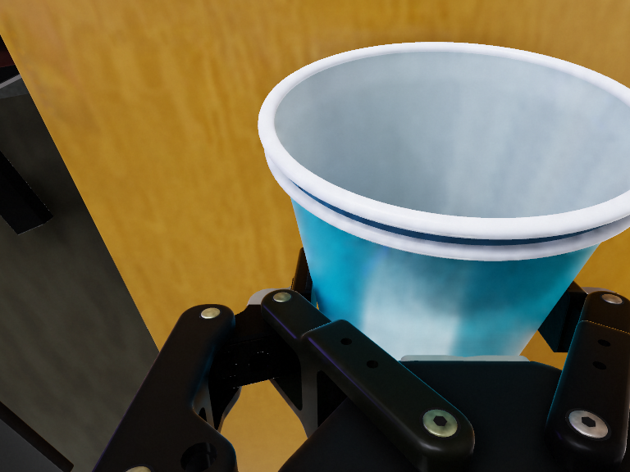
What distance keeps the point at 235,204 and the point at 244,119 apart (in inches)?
1.67

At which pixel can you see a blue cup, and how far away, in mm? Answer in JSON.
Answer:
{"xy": [457, 197], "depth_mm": 167}

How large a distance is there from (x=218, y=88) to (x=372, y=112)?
7.4cm

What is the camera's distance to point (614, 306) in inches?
4.28

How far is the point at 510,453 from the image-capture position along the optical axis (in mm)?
73

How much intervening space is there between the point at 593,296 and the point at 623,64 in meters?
0.118

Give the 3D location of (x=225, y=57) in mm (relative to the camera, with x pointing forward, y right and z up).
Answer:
(178, -37, 74)

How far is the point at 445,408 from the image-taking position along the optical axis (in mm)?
74

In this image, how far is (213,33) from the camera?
6.86 inches

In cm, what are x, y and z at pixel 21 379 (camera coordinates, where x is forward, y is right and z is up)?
(134.0, -88.7, -43.8)

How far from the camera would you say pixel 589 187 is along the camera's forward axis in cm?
11.6

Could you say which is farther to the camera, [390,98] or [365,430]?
[390,98]

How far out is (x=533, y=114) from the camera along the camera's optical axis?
133 millimetres

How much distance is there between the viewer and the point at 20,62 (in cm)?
18.4

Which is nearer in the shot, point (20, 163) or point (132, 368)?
point (20, 163)

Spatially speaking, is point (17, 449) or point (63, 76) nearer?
point (63, 76)

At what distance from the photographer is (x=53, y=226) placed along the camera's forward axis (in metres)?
1.073

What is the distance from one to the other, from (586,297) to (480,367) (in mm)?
52
